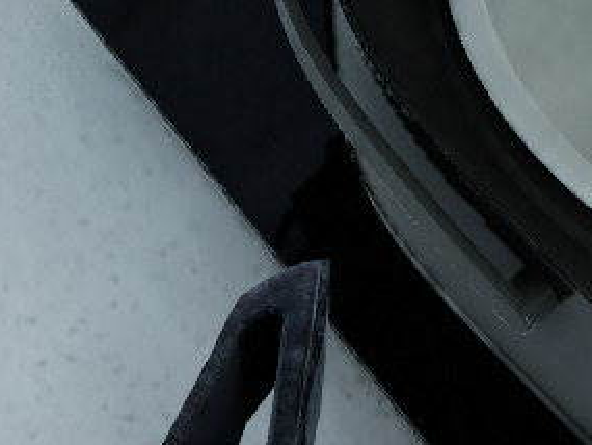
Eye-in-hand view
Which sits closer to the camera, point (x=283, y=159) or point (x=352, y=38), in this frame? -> point (x=352, y=38)
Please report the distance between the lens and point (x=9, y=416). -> 465 mm
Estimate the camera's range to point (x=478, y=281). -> 340 mm
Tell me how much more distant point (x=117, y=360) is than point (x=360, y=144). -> 119 mm
